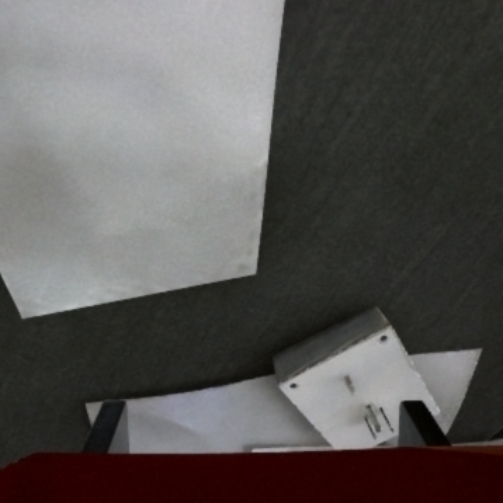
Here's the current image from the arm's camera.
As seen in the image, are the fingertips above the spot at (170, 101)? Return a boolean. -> false
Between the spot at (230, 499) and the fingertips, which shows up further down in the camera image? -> the spot at (230, 499)
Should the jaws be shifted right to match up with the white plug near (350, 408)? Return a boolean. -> true
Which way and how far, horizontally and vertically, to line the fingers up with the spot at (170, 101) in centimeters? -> 3.6 cm to the left, then 10.2 cm up
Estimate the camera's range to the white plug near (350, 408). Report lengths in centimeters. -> 37.0 cm
